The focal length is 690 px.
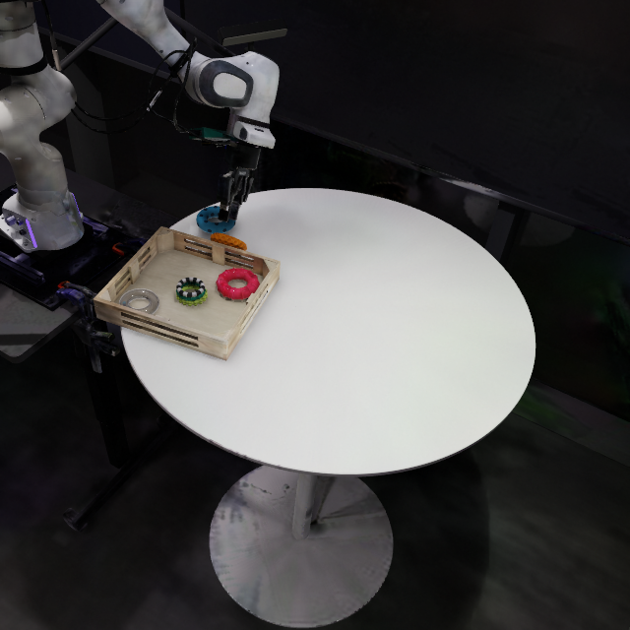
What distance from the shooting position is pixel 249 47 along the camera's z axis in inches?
67.36

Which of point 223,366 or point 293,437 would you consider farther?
point 223,366

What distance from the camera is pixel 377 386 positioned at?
1.371 metres

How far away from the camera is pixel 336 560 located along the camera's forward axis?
7.254 feet

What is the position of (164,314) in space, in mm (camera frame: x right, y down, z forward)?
(-319, -1, 1467)

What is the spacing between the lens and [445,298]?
62.35 inches

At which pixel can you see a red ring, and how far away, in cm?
[245,292], 150.5 cm

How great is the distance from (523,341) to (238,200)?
706 millimetres

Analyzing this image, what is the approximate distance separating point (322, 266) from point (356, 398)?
406mm

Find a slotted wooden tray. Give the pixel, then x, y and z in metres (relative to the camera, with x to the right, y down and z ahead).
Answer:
(201, 321), at (-0.241, 0.014, 1.460)

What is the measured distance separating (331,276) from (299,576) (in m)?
1.068

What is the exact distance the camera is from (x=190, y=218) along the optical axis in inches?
68.17

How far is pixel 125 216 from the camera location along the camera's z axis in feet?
6.179

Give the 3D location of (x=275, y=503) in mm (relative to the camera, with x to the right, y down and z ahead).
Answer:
(-135, 641, 2344)

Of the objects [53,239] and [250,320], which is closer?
[250,320]

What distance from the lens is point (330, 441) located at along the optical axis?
4.143ft

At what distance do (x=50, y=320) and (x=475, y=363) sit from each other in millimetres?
958

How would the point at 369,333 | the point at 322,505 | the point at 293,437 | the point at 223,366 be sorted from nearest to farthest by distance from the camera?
1. the point at 293,437
2. the point at 223,366
3. the point at 369,333
4. the point at 322,505

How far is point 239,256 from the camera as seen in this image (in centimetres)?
158.1
